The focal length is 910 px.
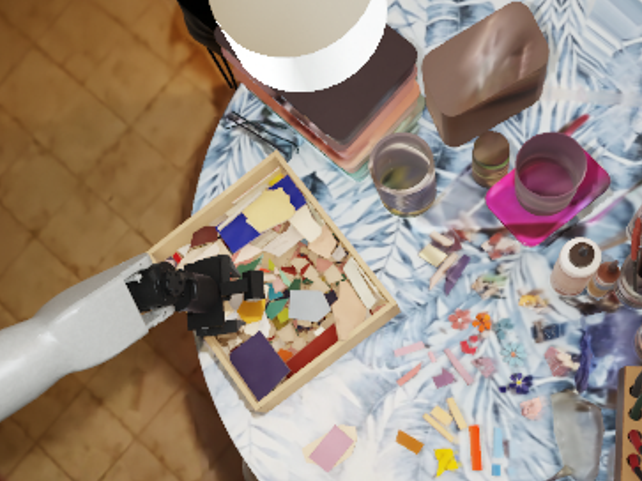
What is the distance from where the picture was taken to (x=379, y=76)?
4.513 feet

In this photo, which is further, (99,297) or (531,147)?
(531,147)

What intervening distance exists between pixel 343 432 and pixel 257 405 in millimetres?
157

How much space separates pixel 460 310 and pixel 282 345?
0.992 feet

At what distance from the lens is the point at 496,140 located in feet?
4.751

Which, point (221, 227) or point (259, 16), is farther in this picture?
point (221, 227)

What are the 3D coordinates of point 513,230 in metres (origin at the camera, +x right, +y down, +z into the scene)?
(0.302, -0.014, 1.461)

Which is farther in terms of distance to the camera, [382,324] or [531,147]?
[382,324]

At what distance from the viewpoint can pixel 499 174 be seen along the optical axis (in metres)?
1.491

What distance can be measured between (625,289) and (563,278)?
3.68 inches

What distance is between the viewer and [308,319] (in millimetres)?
1504

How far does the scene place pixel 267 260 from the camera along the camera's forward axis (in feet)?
5.226

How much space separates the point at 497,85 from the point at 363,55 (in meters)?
1.092

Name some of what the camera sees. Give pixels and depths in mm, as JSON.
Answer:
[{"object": "glasses", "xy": [269, 140], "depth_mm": 1644}]

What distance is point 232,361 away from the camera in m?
1.490

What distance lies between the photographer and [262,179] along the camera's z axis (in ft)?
5.127

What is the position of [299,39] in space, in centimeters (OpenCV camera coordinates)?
(-0.9, -7.9, 36.8)

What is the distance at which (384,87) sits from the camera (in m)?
1.371
